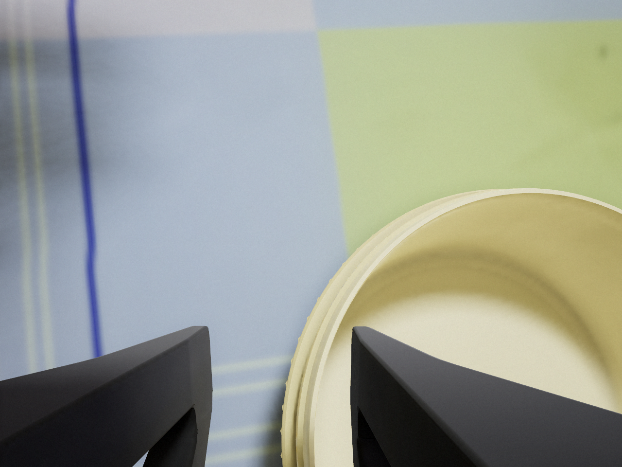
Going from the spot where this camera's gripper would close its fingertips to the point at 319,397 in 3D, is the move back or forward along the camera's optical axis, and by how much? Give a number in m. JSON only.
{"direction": "forward", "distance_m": 0.080}

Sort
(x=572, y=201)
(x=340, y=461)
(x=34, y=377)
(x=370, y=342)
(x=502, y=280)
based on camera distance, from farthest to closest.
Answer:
(x=502, y=280)
(x=340, y=461)
(x=572, y=201)
(x=370, y=342)
(x=34, y=377)

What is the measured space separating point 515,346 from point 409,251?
0.151ft

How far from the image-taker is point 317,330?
15.3 cm

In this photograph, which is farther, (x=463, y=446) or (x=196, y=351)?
(x=196, y=351)

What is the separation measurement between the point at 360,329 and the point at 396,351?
22 mm

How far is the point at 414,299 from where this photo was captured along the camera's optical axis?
0.199 meters

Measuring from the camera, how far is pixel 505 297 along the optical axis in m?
0.205

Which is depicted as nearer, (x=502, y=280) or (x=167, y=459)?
(x=167, y=459)

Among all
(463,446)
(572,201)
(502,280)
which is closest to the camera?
(463,446)

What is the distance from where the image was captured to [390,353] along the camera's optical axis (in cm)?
7.6

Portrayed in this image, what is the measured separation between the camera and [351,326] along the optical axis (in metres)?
0.193

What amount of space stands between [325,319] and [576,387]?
0.332ft

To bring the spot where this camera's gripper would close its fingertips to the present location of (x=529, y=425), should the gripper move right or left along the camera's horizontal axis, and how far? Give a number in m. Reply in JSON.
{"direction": "right", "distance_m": 0.020}

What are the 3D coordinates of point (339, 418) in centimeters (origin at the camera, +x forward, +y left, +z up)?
(18.8, -0.8, -5.2)

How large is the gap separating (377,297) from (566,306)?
0.061m

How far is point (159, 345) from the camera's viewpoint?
8.2cm

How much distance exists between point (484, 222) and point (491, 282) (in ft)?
0.104

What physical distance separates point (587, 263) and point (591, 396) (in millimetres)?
45

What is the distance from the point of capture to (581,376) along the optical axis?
0.673 feet

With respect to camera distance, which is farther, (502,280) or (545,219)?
(502,280)

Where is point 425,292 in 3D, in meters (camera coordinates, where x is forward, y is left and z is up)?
(0.200, -0.034, -0.018)

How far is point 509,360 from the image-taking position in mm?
201

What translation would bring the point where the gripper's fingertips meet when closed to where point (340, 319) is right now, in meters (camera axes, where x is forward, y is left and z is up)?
(0.035, -0.011, 0.003)

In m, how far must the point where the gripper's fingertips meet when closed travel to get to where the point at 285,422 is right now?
0.046

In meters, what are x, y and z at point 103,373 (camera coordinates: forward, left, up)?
(0.063, 0.020, -0.013)

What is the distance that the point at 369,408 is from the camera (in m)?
0.080
